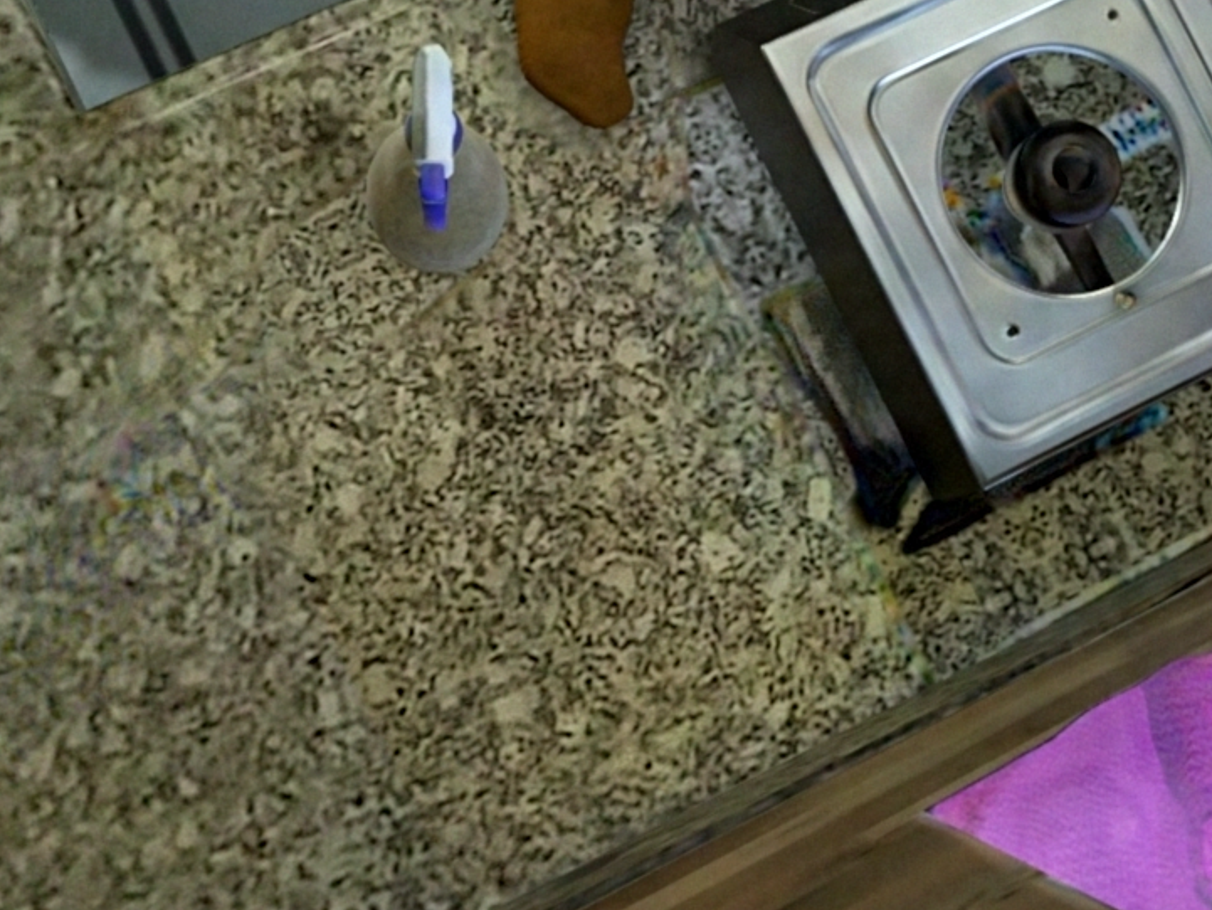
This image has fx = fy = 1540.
A grasp on the dark burner cap @ (1088, 195) requires a jaw opening of about 7.3cm.
As far as I can tell, the dark burner cap @ (1088, 195) is 97.2cm from the camera.
